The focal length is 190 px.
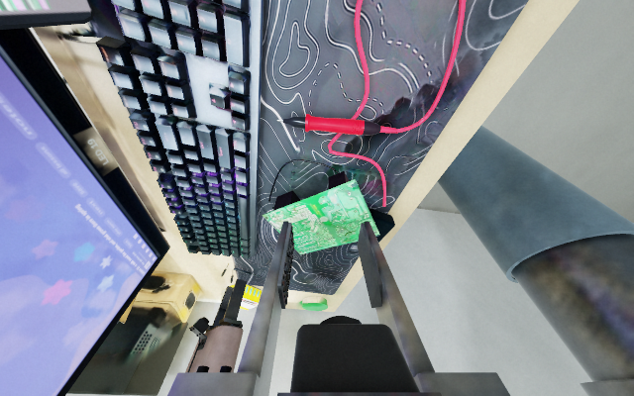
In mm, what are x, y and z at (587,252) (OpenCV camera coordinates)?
(377, 76, 261)

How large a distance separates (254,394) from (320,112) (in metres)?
0.228

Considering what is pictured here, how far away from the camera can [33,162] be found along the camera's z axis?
6.27 inches

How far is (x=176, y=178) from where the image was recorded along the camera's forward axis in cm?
25.0

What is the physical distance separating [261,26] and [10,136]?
0.701ft

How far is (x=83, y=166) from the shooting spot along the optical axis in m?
0.196

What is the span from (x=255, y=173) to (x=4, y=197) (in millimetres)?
199

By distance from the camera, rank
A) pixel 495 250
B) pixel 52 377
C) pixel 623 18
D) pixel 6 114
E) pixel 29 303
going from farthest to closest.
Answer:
pixel 623 18 → pixel 495 250 → pixel 52 377 → pixel 29 303 → pixel 6 114

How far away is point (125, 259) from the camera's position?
26.6cm

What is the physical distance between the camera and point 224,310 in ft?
1.445

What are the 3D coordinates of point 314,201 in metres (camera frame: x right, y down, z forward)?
(-0.003, 0.005, 0.255)

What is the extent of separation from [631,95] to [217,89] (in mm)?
1711

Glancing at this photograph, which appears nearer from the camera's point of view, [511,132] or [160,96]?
[160,96]

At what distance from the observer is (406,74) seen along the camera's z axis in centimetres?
19.1

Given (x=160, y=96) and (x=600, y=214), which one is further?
(x=600, y=214)

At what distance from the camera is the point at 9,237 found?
0.153 meters

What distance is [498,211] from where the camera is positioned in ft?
1.171
